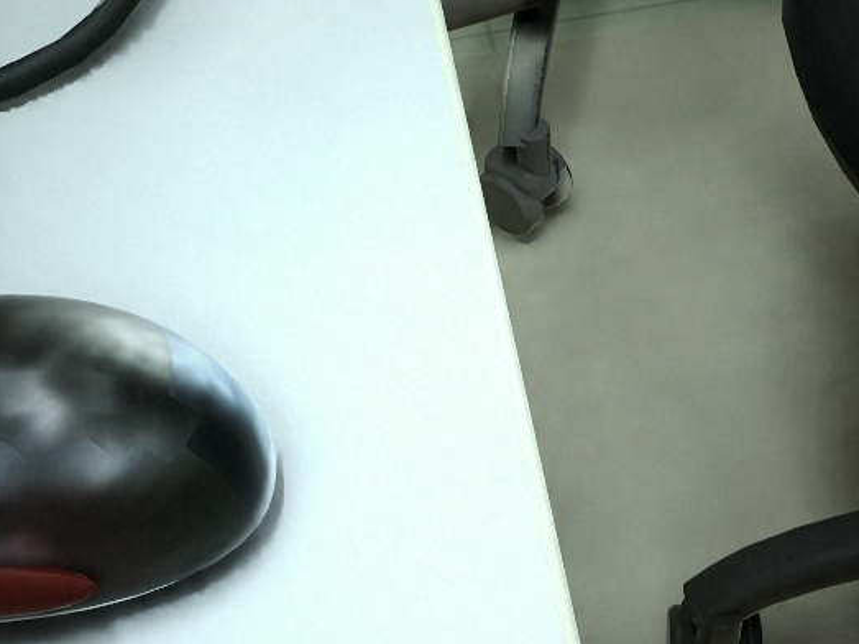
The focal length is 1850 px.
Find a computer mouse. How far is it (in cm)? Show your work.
Pixel: (73, 472)
Opposite edges: (44, 296), (44, 617)
Apparent span = 617 − 296 = 321 px
Actual span ≈ 5.4 cm
Depth = focal length × actual span / apparent span = 1850 × 5.4 / 321 = 31.1 cm
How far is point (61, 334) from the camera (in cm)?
30.3
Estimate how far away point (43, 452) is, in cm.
29.6
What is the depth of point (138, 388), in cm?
30.2
